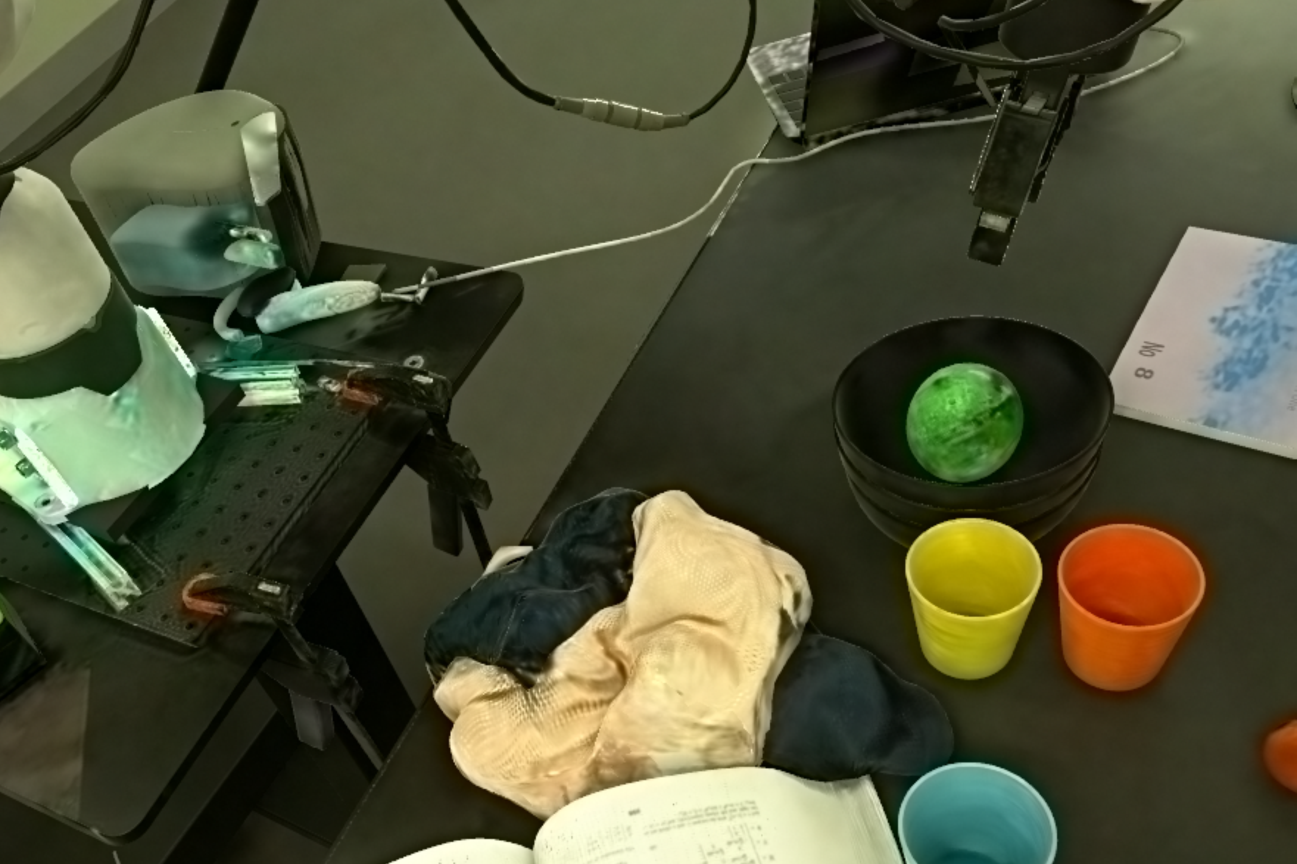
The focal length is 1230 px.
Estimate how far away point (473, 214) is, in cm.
251.8
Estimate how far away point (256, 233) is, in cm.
97.8
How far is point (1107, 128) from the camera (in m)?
1.11
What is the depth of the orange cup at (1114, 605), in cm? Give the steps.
Real span ≈ 9.9 cm
Opposite edges: (1074, 672), (1159, 531)
Span in the image = √((1159 − 1074)² + (672 − 531)²) = 165 px
Depth = focal length × real span ÷ span in the image = 1230 × 9.9 ÷ 165 = 73.8 cm
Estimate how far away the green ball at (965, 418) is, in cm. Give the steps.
Real span ≈ 7.7 cm
Opposite edges: (965, 363), (965, 482)
Span in the image = 482 − 363 = 119 px
Depth = focal length × real span ÷ span in the image = 1230 × 7.7 ÷ 119 = 79.6 cm
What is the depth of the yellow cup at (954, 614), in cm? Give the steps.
Real span ≈ 9.9 cm
Opposite edges: (934, 666), (993, 521)
Span in the image = √((993 − 934)² + (666 − 521)²) = 157 px
Depth = focal length × real span ÷ span in the image = 1230 × 9.9 ÷ 157 = 77.6 cm
